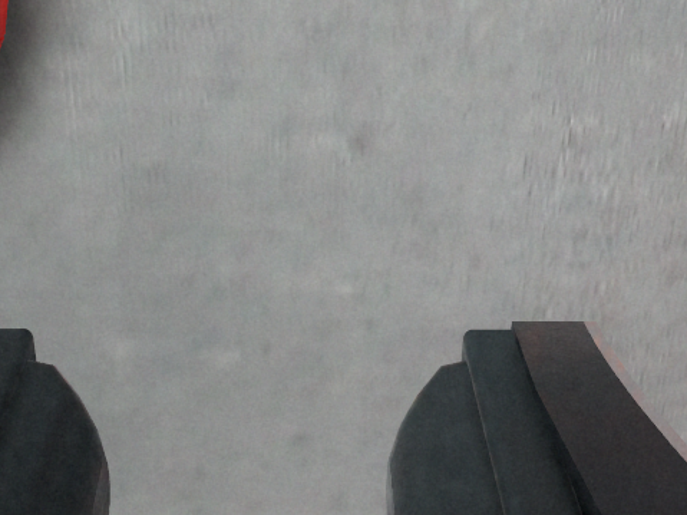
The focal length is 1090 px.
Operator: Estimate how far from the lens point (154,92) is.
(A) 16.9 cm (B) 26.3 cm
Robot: A
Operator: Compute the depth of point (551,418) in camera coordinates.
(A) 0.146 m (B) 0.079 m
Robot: B
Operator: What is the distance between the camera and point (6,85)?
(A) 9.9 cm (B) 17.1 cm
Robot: B
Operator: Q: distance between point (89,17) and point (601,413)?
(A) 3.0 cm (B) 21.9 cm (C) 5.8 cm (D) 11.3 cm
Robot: D
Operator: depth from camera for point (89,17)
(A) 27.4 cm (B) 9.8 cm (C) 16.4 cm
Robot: C
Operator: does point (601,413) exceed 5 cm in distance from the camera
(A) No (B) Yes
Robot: B
